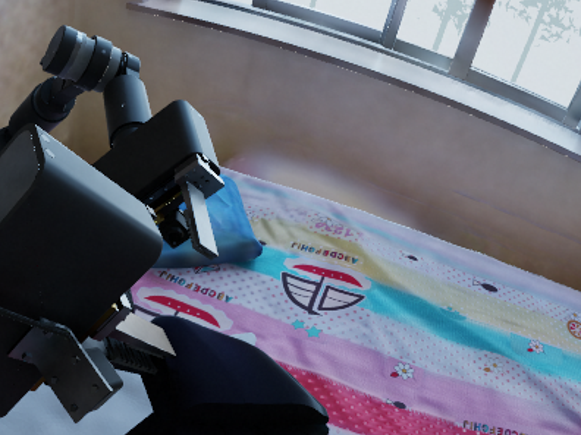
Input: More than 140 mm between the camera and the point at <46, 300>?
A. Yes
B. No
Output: A. Yes
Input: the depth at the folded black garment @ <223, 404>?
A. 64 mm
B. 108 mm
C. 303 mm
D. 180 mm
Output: C. 303 mm
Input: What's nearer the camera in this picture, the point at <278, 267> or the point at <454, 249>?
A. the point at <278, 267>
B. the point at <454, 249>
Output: A. the point at <278, 267>
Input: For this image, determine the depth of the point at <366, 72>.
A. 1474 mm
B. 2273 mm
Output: A. 1474 mm
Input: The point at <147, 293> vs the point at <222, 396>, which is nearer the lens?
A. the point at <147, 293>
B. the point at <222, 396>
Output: B. the point at <222, 396>
